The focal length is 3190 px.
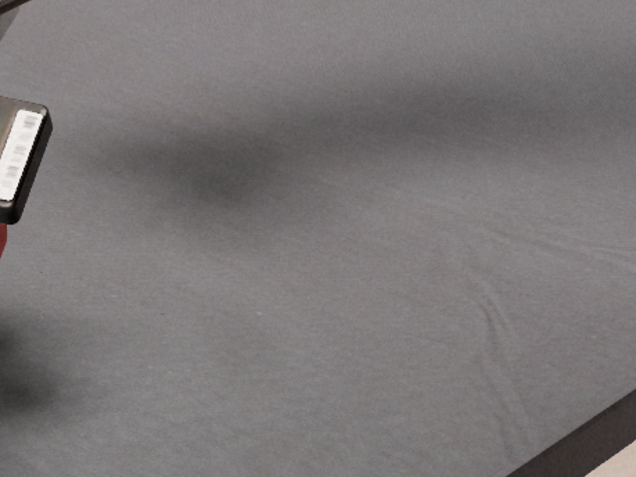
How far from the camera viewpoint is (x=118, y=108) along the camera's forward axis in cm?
167.0

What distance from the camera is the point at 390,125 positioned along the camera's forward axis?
1.698 metres

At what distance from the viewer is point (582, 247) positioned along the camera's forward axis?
1.566 m

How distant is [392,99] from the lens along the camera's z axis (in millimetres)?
1739

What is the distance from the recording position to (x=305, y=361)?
1397 millimetres

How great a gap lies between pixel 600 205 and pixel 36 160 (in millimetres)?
426

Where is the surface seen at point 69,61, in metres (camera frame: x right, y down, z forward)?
(-0.134, -0.096, 1.730)

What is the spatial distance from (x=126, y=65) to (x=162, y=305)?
327mm

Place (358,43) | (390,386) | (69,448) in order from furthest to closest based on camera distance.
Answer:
(358,43) → (390,386) → (69,448)

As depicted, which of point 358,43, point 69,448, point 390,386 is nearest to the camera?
point 69,448

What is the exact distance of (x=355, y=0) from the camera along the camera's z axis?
74.70 inches

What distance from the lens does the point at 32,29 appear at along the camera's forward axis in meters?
1.772

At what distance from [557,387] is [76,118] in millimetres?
359

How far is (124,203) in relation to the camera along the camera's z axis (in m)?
1.546

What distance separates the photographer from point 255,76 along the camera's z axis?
174.5 centimetres

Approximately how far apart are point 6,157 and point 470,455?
23.0 cm

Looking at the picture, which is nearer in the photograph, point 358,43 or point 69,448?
point 69,448

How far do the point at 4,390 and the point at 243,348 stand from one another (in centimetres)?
12.0

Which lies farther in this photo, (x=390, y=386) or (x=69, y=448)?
(x=390, y=386)

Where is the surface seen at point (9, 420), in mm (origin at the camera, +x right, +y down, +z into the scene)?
(-126, 74, 1305)

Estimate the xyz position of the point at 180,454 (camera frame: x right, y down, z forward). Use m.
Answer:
(-0.056, 0.087, 1.295)

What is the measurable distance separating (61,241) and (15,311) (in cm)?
8.8
